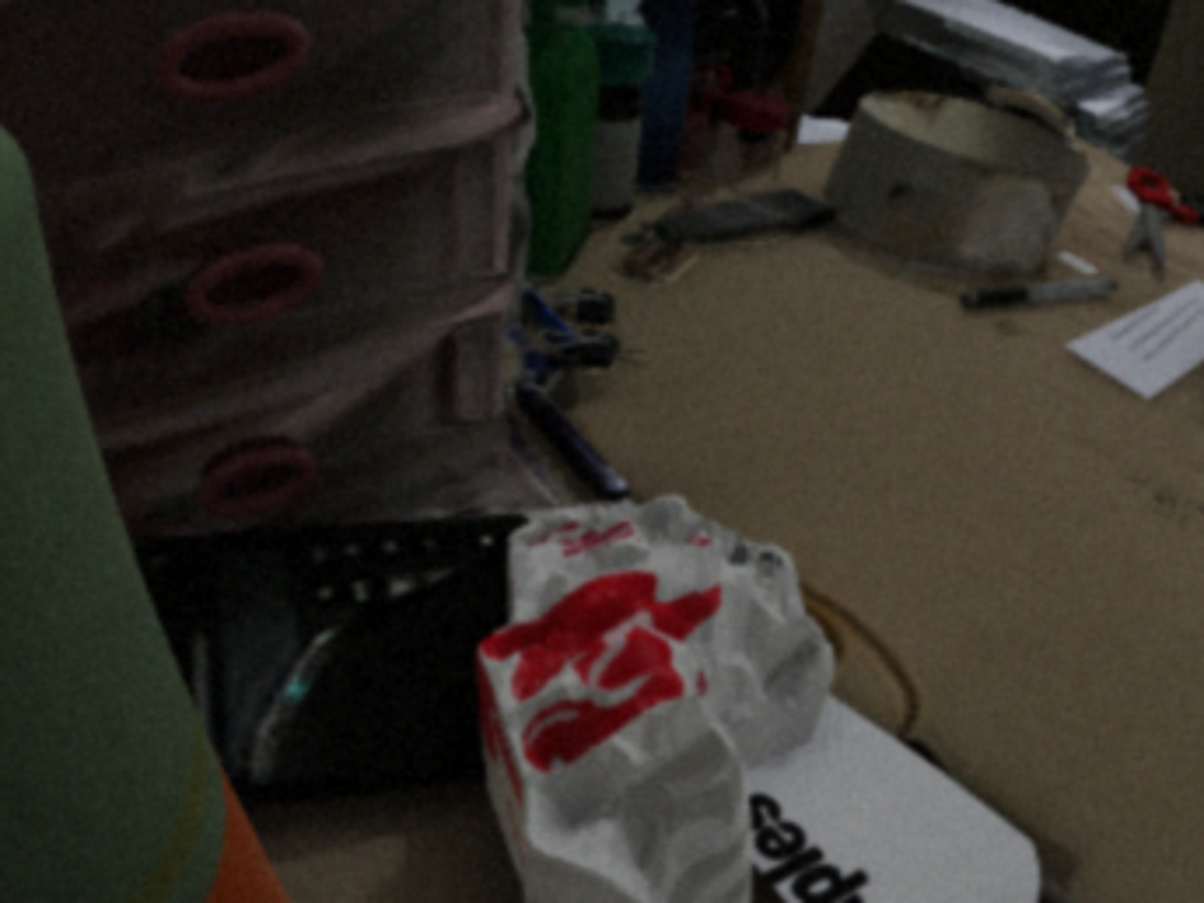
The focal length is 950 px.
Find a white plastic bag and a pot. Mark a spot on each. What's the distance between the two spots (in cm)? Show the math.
White plastic bag: at (642, 733), depth: about 18.6 cm
Pot: at (971, 152), depth: about 63.0 cm
Offset across the image: about 34.5 cm
Depth offset = 63.0 - 18.6 = 44.4 cm
Straight-line distance = sqrt(offset across the image^2 + depth offset^2) = sqrt(34.5^2 + 44.4^2) = 56.2 cm
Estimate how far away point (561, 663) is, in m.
0.20
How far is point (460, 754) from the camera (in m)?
0.23
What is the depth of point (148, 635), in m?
0.12
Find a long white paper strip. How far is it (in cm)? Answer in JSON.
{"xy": [1174, 330], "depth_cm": 52.1}
